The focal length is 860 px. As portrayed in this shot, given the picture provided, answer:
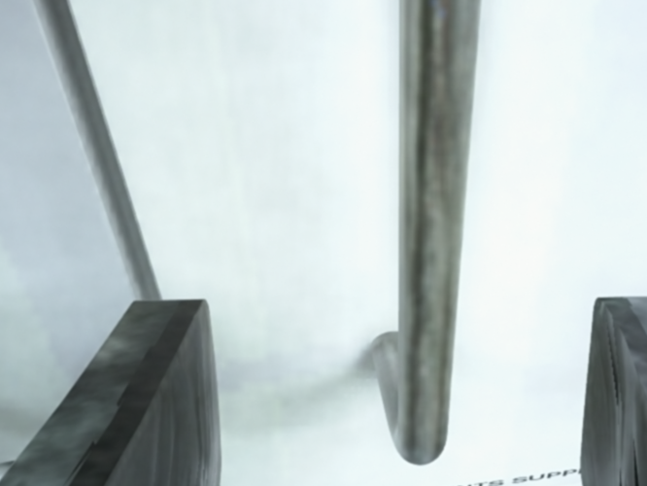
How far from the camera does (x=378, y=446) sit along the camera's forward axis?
7.18 inches

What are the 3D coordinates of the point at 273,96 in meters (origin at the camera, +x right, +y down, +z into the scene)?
(-0.007, -0.020, 0.118)

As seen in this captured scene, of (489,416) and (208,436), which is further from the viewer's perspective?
(489,416)

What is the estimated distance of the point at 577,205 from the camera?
0.453 ft

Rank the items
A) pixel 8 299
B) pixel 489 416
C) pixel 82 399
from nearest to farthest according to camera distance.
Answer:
pixel 82 399 < pixel 8 299 < pixel 489 416

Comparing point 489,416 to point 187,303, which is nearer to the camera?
point 187,303

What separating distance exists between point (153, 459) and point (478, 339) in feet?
0.341

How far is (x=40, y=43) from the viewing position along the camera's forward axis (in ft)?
0.360

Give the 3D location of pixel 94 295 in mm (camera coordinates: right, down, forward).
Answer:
(-36, 8, 141)

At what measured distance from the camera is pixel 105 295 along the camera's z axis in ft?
0.464

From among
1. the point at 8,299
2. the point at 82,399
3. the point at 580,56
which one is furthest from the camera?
the point at 8,299

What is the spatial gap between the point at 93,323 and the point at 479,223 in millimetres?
66

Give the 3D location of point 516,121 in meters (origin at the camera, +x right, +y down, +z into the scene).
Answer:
(0.028, -0.018, 0.125)

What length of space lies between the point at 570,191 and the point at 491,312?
30mm

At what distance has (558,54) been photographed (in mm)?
118

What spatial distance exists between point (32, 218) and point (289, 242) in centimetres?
3.8

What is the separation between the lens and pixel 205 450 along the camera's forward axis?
78 mm

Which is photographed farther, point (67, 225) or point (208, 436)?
point (67, 225)

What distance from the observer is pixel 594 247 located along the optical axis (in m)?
0.146

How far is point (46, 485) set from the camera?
55 millimetres

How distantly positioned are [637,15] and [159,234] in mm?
75

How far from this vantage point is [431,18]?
3.08 inches

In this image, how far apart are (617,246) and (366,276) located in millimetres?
44
